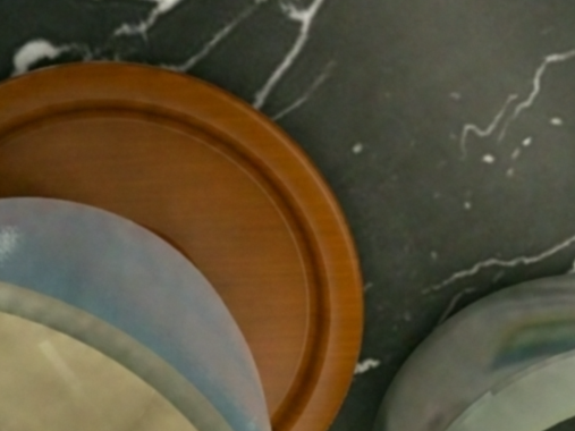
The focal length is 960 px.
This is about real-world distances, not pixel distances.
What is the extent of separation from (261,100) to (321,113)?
0.045 feet

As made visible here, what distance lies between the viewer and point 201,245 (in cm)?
21.2

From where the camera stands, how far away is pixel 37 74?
0.198 meters

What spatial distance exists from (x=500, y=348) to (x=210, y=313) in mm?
83

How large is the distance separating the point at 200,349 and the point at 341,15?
4.44 inches

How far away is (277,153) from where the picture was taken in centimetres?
20.3

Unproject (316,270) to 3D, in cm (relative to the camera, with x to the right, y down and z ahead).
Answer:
(0.7, 1.2, 21.2)

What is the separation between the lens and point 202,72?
0.209 metres

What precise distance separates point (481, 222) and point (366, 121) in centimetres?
3.6

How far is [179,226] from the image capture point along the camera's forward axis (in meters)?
0.211

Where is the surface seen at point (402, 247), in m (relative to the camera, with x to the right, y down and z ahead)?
(0.026, 0.007, 0.220)

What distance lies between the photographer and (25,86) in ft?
0.650

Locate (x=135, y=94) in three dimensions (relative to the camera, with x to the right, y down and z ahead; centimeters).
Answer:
(-3.2, -2.5, 19.9)

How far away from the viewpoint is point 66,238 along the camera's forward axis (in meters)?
0.124

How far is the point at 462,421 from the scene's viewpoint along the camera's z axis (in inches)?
7.31

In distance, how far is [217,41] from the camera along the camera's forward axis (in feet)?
0.681

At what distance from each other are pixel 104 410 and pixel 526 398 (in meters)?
0.086

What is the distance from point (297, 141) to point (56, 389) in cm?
7.5
